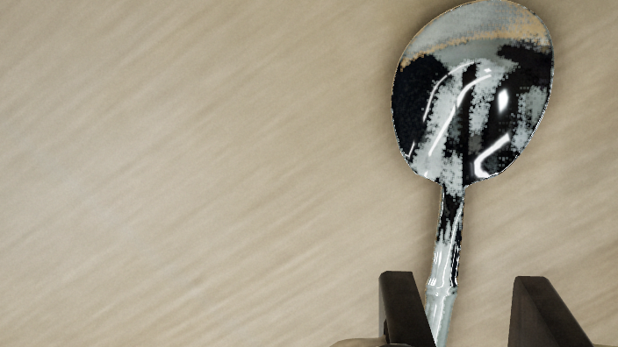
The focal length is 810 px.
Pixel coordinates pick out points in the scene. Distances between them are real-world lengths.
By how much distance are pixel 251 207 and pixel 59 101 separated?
5.3 centimetres

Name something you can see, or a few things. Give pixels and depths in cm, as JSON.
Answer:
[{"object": "silver spoon", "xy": [471, 91], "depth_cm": 18.6}]

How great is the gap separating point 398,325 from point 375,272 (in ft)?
0.224

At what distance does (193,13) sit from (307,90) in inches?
1.23

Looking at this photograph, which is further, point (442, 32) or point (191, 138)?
point (191, 138)

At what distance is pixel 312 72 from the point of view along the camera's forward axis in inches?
7.32

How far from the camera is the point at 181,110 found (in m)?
0.191

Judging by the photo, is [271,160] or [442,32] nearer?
[442,32]

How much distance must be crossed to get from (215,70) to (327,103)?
0.089 feet

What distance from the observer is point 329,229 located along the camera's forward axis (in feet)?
0.671

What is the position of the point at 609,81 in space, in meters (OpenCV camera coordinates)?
(0.069, -0.021, 0.186)

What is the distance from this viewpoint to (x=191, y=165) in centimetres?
19.7

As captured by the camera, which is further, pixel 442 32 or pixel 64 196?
pixel 64 196

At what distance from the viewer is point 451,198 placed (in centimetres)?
19.3

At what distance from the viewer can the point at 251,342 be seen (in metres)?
0.221

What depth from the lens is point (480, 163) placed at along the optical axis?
0.629ft

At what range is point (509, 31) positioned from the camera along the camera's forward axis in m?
0.171

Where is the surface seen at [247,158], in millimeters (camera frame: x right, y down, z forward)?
(-15, -4, 196)
